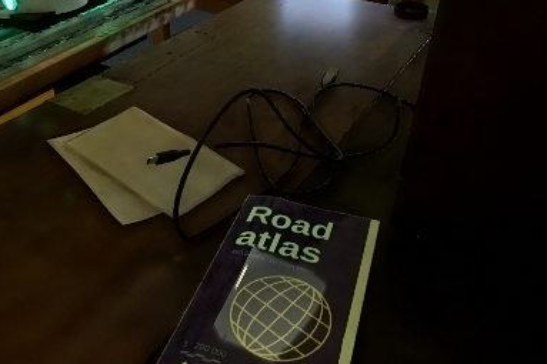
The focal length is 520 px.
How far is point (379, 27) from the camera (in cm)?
79.7
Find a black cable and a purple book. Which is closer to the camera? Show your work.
Black cable: at (332, 76), depth ~ 62.0 cm
Purple book: at (292, 293), depth ~ 33.4 cm
Depths: 33.4 < 62.0
Closer: purple book
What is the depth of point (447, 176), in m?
0.37
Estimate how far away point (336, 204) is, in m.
0.45
